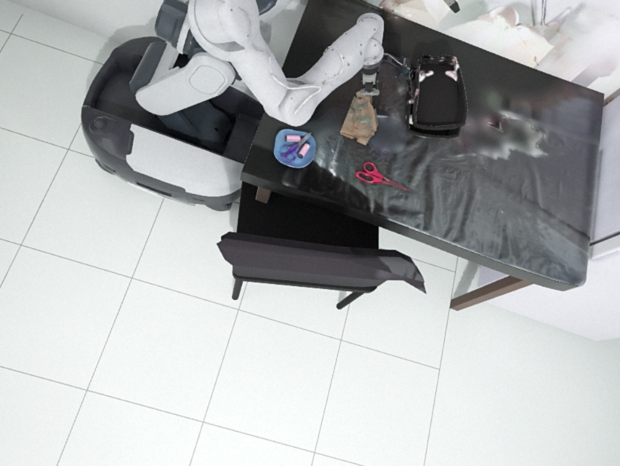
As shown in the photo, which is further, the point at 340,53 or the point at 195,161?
the point at 195,161

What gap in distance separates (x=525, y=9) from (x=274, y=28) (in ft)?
3.08

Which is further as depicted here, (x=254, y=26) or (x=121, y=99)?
(x=121, y=99)

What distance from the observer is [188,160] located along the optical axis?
192.2 centimetres

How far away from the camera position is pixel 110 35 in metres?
2.39

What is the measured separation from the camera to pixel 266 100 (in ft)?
4.05

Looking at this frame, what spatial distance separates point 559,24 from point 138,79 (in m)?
1.42

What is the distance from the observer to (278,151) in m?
1.53

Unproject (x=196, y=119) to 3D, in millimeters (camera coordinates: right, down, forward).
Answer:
(-459, -460, 2039)

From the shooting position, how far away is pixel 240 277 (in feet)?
5.62

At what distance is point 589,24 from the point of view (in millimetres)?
1603

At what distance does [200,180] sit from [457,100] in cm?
97.2

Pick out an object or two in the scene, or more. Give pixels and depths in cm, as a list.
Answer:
- black container [426,105]: 163.0 cm
- blue dish [311,152]: 154.3 cm
- red scissors [376,180]: 155.6 cm

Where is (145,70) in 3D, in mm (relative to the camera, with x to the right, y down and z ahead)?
(-574, -567, 1761)

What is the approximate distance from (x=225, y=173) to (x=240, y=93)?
1.174ft

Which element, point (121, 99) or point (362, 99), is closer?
point (362, 99)

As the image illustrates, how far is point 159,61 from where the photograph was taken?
1775 millimetres

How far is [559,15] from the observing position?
63.22 inches
